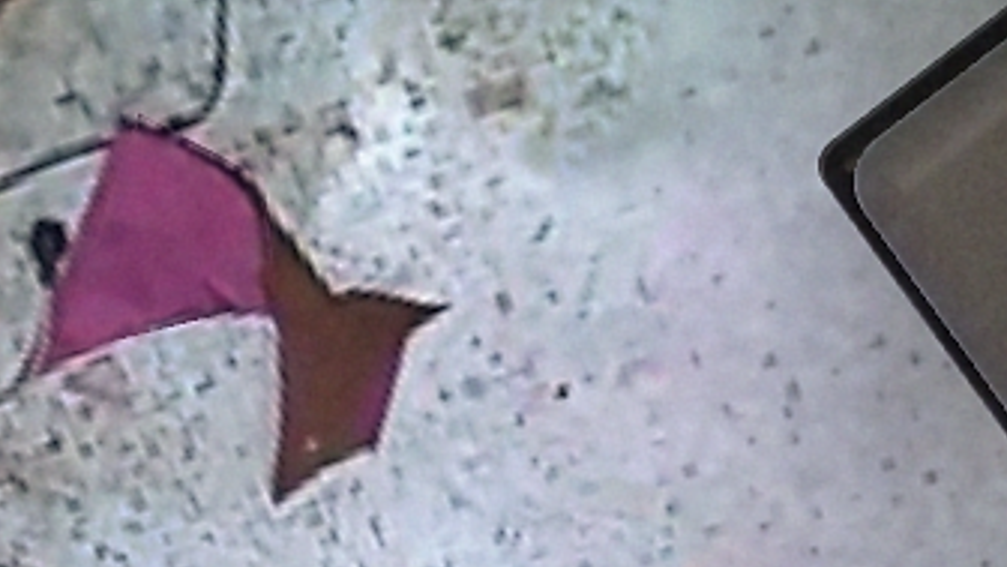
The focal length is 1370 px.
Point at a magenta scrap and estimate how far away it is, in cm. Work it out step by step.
Pixel: (184, 241)
Edges: (96, 233), (278, 298)
Size in pixels = √((278 - 96)² + (298 - 233)²) = 193 px
Actual size ≈ 17.0 cm
Depth = focal length × actual size / size in pixels = 1370 × 17.0 / 193 = 120.7 cm
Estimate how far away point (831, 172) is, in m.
1.13
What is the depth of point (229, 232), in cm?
123.1
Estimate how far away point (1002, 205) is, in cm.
104.4
